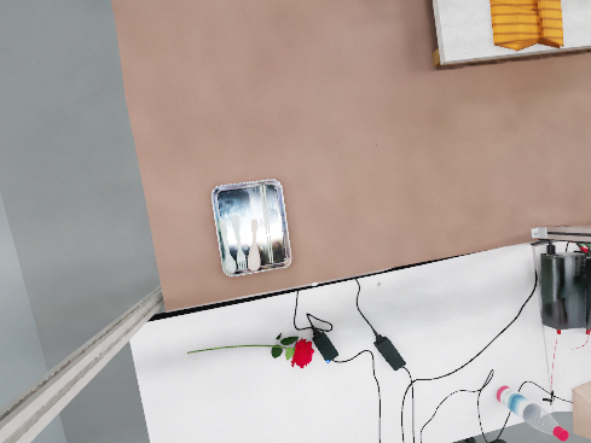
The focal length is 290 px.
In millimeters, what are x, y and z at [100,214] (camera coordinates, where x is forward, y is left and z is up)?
(1431, 964, 35)

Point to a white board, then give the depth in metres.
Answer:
[462,35], 0.842 metres

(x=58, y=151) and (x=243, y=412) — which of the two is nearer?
(x=243, y=412)

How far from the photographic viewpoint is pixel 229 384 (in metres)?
0.835

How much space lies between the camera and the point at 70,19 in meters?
1.399

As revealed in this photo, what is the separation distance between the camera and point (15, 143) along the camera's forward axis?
136.8cm

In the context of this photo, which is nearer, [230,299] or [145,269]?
[230,299]

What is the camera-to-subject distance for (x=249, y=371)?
2.770ft

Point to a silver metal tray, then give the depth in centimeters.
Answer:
(249, 204), 83.2 centimeters

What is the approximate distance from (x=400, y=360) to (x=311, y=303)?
326mm

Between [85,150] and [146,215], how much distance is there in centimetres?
42.1

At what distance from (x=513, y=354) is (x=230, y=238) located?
1008 millimetres

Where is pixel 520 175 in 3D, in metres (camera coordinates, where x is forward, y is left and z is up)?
(0.971, -0.730, 0.148)

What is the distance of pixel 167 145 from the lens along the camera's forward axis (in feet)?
2.616

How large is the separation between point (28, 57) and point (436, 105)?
5.898 feet

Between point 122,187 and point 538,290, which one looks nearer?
point 538,290

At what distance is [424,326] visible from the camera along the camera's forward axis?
0.930 m

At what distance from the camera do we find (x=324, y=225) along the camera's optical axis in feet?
2.856

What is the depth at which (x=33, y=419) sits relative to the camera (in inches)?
13.65
